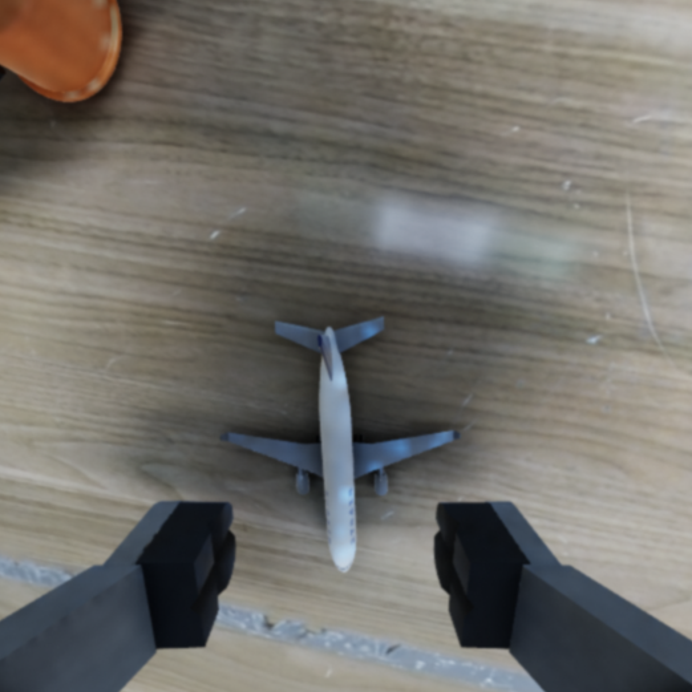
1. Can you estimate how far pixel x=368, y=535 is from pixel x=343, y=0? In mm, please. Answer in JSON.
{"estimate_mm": 267}
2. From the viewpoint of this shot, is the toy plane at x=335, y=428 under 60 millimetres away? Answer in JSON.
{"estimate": false}
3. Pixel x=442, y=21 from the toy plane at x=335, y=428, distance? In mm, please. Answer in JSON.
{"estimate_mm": 182}
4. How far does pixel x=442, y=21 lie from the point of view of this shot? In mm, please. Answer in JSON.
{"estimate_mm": 140}
